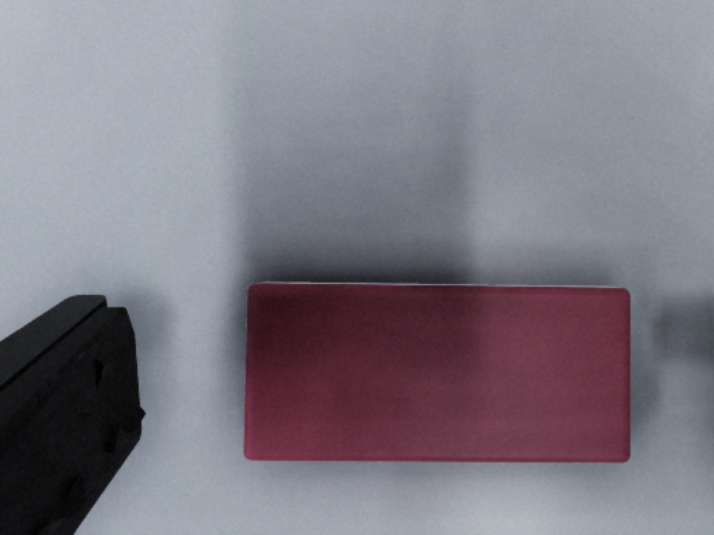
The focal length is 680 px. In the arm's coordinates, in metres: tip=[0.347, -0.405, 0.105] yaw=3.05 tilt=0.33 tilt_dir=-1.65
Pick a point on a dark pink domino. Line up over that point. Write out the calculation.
Dark pink domino: pixel (316, 364)
Spot straight below the gripper: (438, 364)
Gap right in the image ≈ -0.013 m
Gap up in the image ≈ 0.000 m
Image right, in the arm's axes = (cos(yaw), sin(yaw)) = (cos(3.05), sin(3.05)) = (-0.996, 0.091)
Image up, in the arm's axes = (-sin(yaw), cos(yaw)) = (-0.091, -0.996)
Move = gap right × image right + gap up × image up = -0.013 × (-0.996, 0.091) + 0.000 × (-0.091, -0.996) = (0.013, -0.001) m
Goal = tip + move = (0.347, -0.405) + (0.013, -0.001) = (0.360, -0.406) m
Length of the move = √(0.013² + (-0.001)²) = 0.013 m
Lined up before the move (within 0.02 m)? 0.013 < 0.02, so yes
